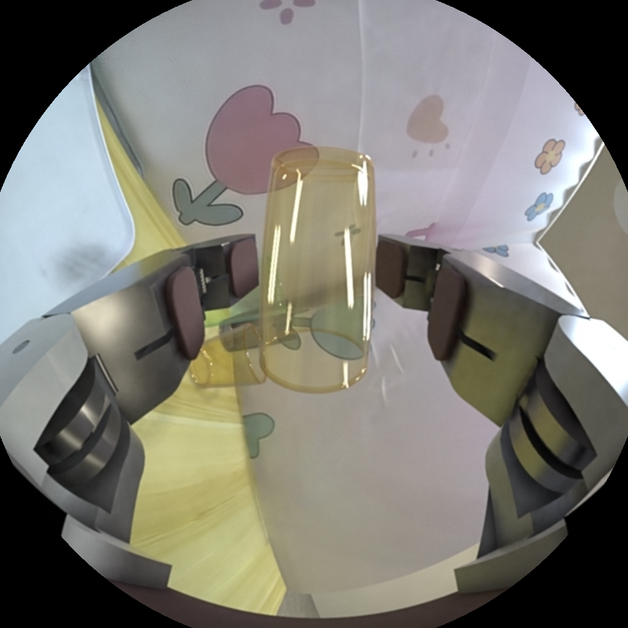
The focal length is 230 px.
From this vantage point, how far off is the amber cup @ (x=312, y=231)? 10.5cm.
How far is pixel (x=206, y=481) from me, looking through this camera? 20.8cm.
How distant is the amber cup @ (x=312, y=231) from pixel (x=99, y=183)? 22.7cm.
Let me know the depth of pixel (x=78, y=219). 10.9cm.
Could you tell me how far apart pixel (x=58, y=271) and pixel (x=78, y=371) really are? 16.2cm.
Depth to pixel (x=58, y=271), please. 9.1cm.
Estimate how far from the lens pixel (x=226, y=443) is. 29.4cm.
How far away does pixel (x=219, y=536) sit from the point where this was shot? 16.8cm.
